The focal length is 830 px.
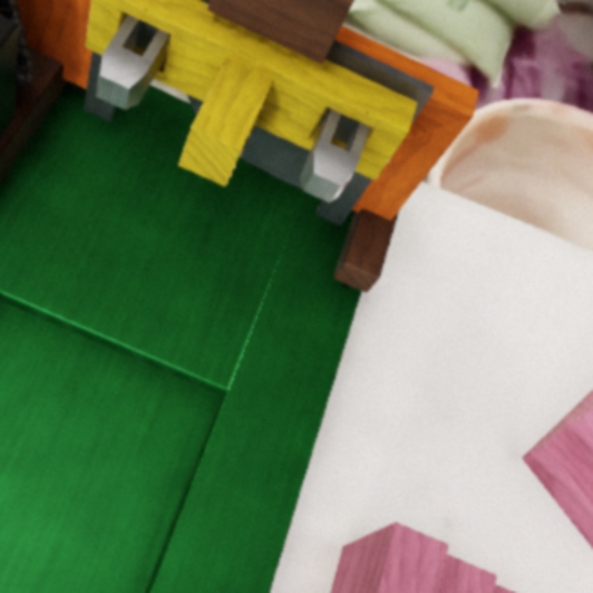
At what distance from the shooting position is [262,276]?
0.275 metres

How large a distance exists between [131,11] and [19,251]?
0.271 feet

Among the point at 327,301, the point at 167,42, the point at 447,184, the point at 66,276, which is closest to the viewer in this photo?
the point at 167,42

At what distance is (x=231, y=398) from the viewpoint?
0.255m

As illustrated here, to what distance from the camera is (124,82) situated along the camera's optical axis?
0.209 m

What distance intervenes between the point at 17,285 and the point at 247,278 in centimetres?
7.1

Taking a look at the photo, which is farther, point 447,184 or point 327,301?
point 447,184

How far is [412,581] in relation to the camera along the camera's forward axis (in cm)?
22.1

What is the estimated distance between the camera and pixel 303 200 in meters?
0.293

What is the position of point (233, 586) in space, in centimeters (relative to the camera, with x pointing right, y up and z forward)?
(-1.7, -7.7, 23.4)

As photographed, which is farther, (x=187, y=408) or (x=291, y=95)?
(x=187, y=408)

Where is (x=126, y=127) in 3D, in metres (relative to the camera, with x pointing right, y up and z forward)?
(-0.058, 0.058, 0.282)

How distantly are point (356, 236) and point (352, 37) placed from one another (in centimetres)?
7.0

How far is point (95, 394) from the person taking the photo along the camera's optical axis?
0.248 m

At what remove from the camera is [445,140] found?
0.796ft

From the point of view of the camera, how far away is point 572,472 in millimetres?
277

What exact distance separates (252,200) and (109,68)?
0.087 metres
